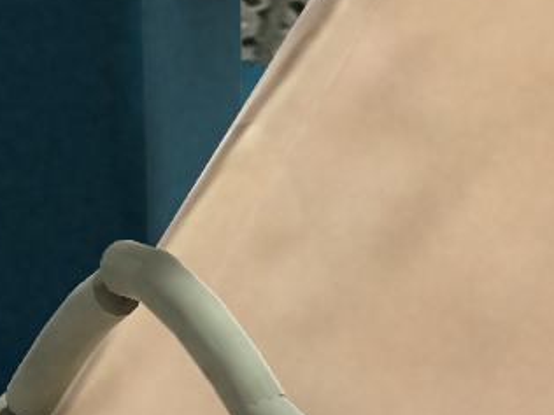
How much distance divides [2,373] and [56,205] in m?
0.091

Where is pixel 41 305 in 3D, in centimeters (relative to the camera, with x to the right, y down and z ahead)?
(-9.3, 3.9, 136.8)

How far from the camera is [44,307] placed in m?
1.368

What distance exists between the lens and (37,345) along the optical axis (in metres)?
0.656

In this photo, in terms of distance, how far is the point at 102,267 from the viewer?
63.2 cm

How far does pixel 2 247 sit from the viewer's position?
1.358 m

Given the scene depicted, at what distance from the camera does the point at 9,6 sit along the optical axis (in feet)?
4.242

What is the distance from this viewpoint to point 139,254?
0.626 meters

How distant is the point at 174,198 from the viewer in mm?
1375

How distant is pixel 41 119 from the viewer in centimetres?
131.7

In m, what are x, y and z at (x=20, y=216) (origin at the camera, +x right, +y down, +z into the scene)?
(-0.100, 0.003, 1.346)

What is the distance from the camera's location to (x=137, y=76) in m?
1.305

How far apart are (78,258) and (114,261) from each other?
2.367 feet

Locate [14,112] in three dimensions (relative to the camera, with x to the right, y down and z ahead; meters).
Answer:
(-0.100, -0.036, 1.320)
